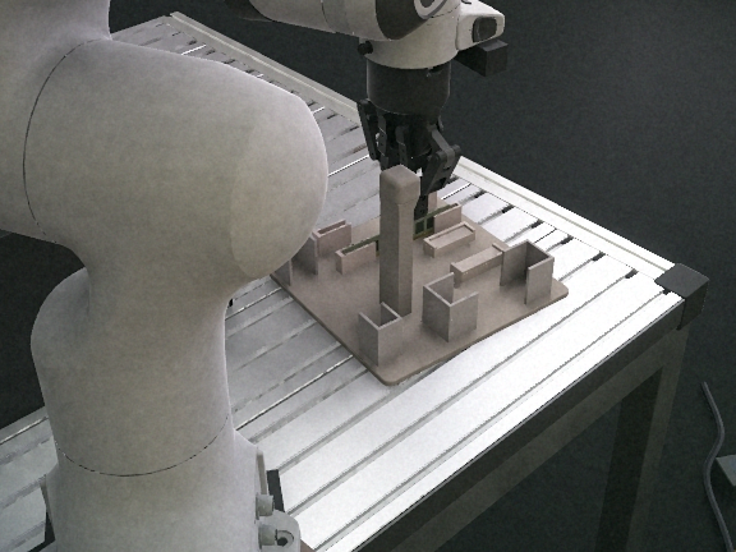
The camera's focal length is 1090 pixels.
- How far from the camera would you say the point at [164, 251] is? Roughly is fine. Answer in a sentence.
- It's 52 cm away.
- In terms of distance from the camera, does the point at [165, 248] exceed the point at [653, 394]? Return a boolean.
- False
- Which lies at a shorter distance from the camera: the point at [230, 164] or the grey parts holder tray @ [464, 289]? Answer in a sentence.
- The point at [230, 164] is closest.
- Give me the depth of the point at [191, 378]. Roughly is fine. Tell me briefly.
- Estimated at 63 cm.
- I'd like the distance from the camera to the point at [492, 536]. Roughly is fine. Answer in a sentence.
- I'd estimate 179 cm.
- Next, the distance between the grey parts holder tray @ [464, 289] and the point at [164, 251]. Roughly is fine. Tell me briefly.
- About 55 cm, straight-line.
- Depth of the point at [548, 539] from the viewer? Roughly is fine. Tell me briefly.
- 178 cm.
